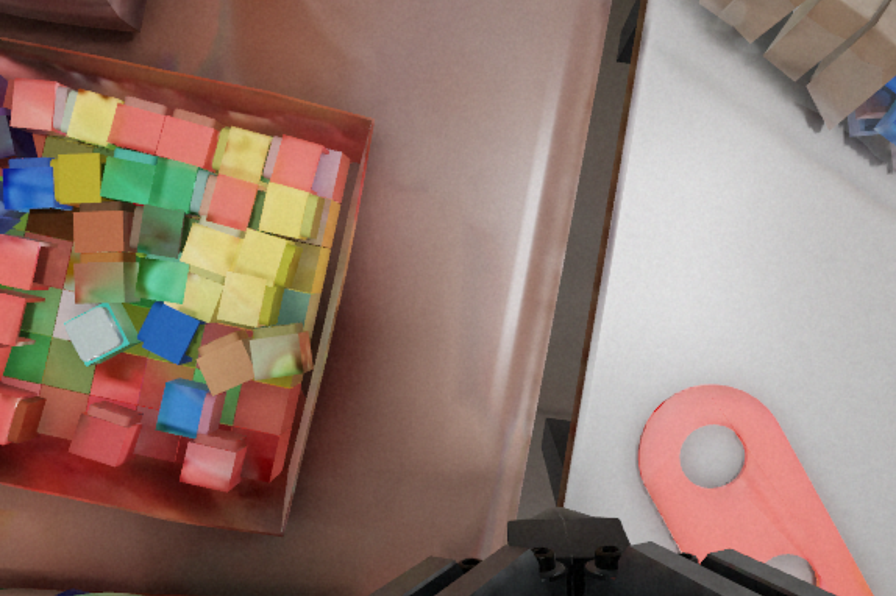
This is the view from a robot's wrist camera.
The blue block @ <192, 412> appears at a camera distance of 27 centimetres.
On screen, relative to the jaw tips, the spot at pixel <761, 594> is lower.
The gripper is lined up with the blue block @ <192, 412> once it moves 11 centimetres to the left and 2 centimetres up.
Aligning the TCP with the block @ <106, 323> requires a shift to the left.
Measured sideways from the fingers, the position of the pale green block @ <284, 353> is 8 centimetres to the left.
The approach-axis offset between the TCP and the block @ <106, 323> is 4 centimetres.
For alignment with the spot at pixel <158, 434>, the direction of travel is left.
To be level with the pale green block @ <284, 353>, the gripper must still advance 4 centimetres.
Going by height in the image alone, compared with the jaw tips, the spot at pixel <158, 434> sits higher.
